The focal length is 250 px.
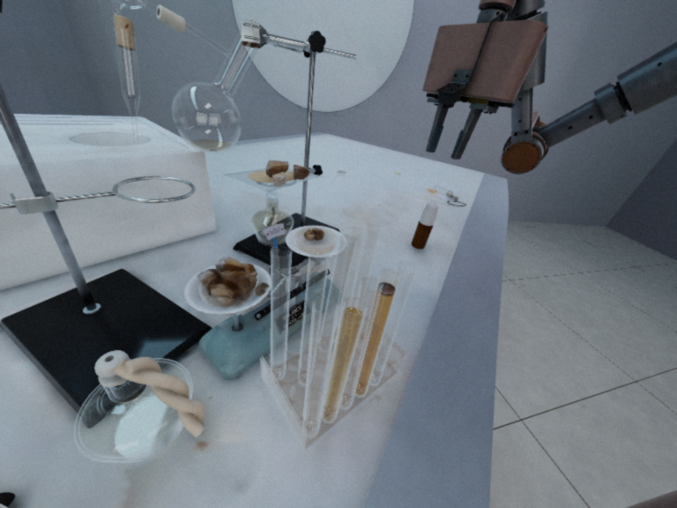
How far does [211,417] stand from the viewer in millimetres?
243

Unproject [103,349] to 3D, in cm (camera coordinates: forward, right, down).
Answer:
(27.0, -25.2, 10.3)

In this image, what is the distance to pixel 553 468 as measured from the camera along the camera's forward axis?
0.915 meters

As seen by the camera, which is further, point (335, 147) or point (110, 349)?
point (335, 147)

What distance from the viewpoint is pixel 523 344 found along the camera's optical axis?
139.2 cm

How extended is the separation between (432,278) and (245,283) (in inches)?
14.15

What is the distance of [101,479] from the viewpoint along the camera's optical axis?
19.8 cm

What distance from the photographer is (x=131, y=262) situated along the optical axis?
406 millimetres

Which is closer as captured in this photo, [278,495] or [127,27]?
[278,495]

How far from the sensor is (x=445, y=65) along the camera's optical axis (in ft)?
1.259

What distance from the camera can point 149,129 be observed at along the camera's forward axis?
0.513m

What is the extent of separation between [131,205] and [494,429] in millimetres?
1361

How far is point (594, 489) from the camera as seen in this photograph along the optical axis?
2.890 feet

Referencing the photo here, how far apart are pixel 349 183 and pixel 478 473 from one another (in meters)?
0.804

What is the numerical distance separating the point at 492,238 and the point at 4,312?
917mm

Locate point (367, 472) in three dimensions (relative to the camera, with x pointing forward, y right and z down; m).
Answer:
(0.225, 0.026, 0.194)

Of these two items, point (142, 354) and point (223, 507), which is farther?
point (142, 354)

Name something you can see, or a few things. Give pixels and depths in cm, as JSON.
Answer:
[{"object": "glass test tube", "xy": [348, 315], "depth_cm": 16.2}, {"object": "clear round bottom flask", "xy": [206, 128], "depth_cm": 36.5}, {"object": "brown bottle", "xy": [420, 236], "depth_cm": 55.1}, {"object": "silver clamp rod", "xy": [253, 34], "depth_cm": 36.6}, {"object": "black base stand", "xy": [50, 335], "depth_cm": 27.5}, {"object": "clear glass container", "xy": [122, 431], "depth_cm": 18.2}]
